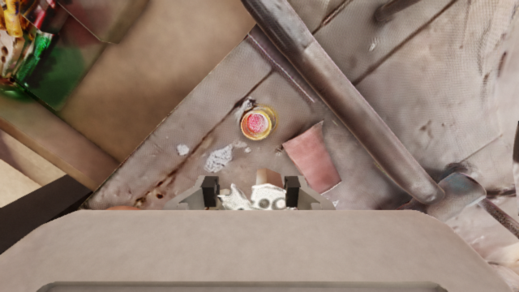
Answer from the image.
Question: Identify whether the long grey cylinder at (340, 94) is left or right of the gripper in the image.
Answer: Hmm, right.

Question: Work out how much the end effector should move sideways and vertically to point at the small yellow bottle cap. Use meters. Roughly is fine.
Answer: Translate 0.01m to the right and 0.02m up.

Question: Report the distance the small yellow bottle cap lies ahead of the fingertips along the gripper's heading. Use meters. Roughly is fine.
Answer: About 0.08m.

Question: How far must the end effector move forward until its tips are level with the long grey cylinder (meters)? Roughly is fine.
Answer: About 0.06m, forward only.

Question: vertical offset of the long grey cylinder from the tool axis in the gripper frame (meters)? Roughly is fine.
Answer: About 0.06m up.

